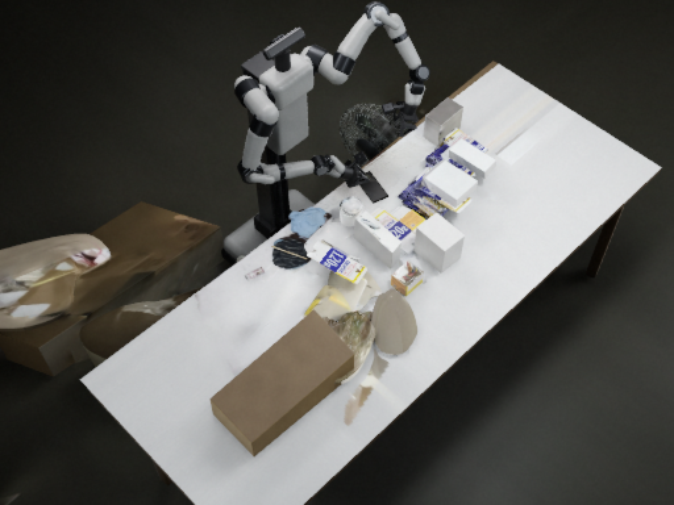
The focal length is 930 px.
- depth reading for the light blue rag seen at (x=303, y=222): 12 ft
- the grey block seen at (x=440, y=121) range from camera: 13 ft
- the white block seen at (x=457, y=151) distance from viewpoint: 12 ft
- camera depth of the spot at pixel (x=383, y=272): 12 ft
- the brown cardboard box seen at (x=291, y=384) depth estimate: 10 ft
- depth to the spot at pixel (x=338, y=119): 17 ft
- further back: the spot at pixel (x=415, y=297) or the spot at pixel (x=440, y=67): the spot at pixel (x=440, y=67)
- estimated depth of the spot at pixel (x=606, y=233): 14 ft
